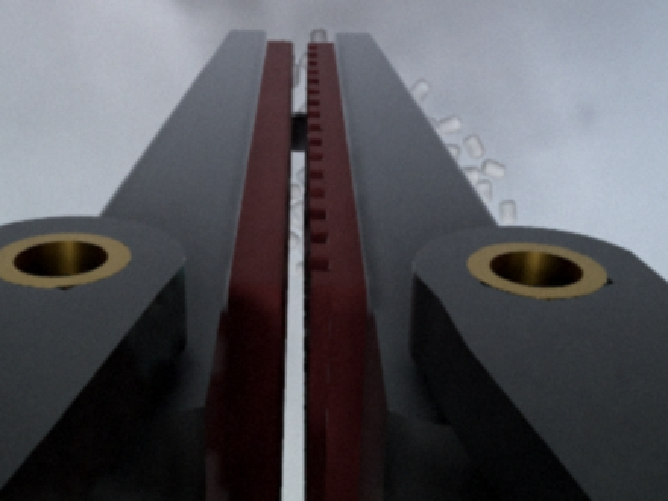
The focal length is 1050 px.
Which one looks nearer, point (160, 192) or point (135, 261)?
point (135, 261)

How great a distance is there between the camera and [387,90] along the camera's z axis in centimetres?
9.6

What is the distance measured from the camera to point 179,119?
85 mm

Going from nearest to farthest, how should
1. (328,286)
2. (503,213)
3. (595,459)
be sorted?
(595,459), (328,286), (503,213)

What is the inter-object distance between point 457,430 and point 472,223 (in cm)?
2.6

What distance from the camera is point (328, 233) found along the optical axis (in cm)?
6.5

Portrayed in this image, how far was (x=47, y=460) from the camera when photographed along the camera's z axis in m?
0.033

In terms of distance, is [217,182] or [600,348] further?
[217,182]

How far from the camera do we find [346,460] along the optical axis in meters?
0.061

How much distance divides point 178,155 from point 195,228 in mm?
15

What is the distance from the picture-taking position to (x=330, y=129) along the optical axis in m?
0.086

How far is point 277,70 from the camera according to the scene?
0.106 m

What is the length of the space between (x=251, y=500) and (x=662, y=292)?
0.029m

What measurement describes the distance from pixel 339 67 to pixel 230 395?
5.4cm

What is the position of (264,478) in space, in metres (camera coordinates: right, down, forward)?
(-0.004, 0.013, 0.061)

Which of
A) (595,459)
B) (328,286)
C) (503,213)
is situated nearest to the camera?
(595,459)

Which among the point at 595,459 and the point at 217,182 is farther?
the point at 217,182

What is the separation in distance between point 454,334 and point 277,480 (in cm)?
2.4

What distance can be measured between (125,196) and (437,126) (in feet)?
0.404

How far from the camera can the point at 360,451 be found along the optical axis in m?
0.060

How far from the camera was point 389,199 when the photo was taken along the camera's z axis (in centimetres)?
6.8

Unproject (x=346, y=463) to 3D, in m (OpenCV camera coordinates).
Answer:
(0.001, 0.012, 0.061)

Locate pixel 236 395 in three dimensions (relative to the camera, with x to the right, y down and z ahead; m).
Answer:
(-0.006, 0.008, 0.059)
